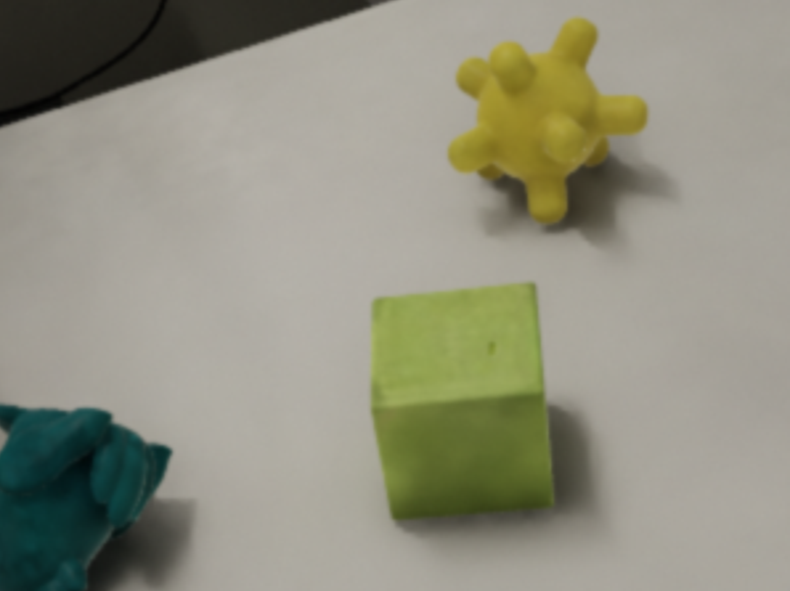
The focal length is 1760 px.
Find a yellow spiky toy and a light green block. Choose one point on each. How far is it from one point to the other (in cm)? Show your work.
Yellow spiky toy: at (528, 136), depth ≈ 65.7 cm
Light green block: at (428, 382), depth ≈ 55.5 cm
Difference in the image plane ≈ 11.1 cm
Depth difference = 65.7 - 55.5 = 10.2 cm
Distance = √(difference in the image plane² + depth difference²) = √(11.1² + 10.2²) = 15.1 cm
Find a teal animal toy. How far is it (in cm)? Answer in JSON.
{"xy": [56, 478], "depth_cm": 56.5}
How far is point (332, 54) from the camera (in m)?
0.789
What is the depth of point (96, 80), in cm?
195.4
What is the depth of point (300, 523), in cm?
59.7
